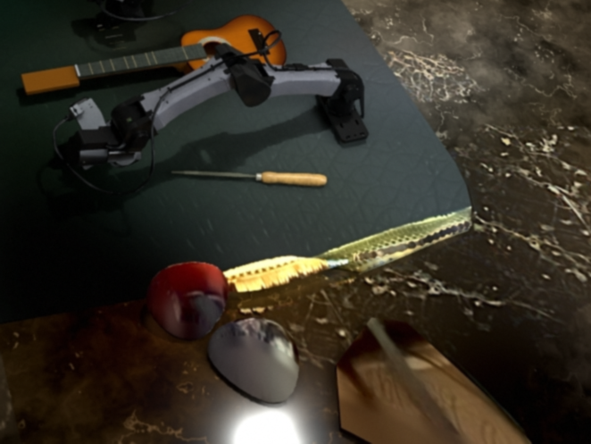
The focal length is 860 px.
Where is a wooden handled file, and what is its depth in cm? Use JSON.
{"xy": [276, 177], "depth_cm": 189.9}
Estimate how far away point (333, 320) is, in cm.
175.0
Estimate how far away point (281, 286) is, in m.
1.77
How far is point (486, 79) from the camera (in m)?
2.24
